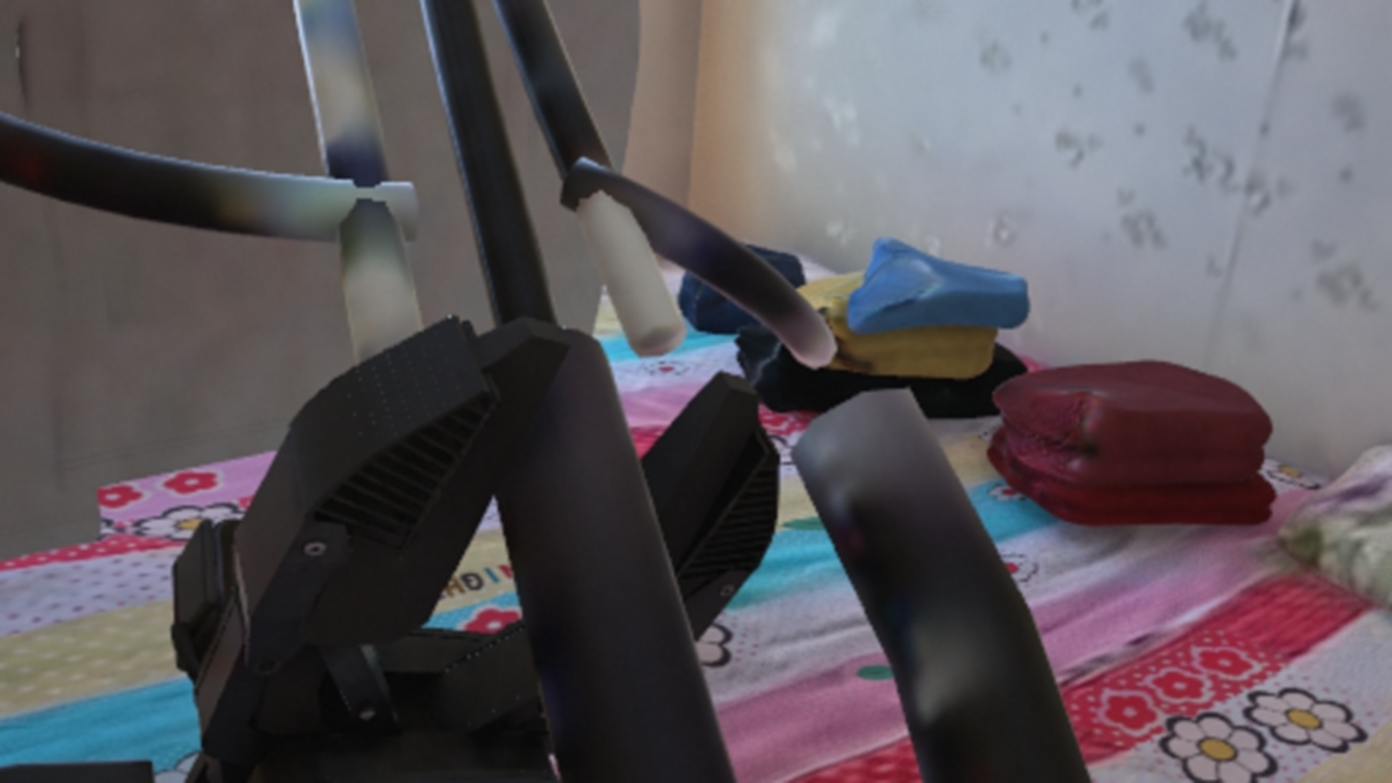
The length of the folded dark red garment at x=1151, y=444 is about 28 centimeters.
